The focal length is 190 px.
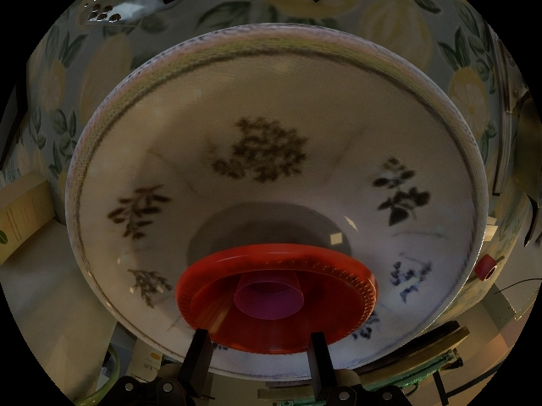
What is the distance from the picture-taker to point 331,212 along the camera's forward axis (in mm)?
136

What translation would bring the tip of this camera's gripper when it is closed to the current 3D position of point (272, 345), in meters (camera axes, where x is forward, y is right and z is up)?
(0.057, 0.008, -0.058)

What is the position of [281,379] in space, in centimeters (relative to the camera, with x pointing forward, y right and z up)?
(18.4, 1.4, -23.6)

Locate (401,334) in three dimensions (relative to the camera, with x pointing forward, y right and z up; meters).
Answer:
(0.146, 0.146, -0.147)

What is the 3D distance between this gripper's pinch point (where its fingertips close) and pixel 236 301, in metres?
0.049

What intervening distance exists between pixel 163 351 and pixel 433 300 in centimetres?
29.6

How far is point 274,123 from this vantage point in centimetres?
9.2

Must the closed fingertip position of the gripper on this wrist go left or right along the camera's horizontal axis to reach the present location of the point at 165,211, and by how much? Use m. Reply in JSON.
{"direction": "left", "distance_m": 0.072}

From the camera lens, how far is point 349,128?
88 mm

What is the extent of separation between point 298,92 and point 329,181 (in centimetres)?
6.6

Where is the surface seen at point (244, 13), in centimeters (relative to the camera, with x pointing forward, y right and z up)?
(8.4, -1.8, 12.6)

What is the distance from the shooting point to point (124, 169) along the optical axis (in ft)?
0.287

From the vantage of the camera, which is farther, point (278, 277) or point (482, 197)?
point (278, 277)

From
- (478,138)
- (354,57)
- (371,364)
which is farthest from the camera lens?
(371,364)

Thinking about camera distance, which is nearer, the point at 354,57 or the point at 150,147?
the point at 354,57

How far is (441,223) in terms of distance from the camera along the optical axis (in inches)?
4.05

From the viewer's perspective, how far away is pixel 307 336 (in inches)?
6.05

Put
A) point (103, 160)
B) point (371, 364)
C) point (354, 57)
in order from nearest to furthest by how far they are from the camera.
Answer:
point (354, 57), point (103, 160), point (371, 364)

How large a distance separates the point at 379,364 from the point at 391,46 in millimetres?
601

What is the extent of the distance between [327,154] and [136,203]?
0.428 feet

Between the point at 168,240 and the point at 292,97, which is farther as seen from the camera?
the point at 168,240

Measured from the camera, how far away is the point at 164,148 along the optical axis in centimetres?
9.1

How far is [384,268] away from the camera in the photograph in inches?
6.17

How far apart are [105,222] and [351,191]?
6.89 inches

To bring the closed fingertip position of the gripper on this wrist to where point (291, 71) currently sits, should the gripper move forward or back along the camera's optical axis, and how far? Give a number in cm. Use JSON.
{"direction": "back", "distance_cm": 3.9}

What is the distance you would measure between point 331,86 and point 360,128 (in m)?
0.032

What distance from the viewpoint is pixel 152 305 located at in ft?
0.528
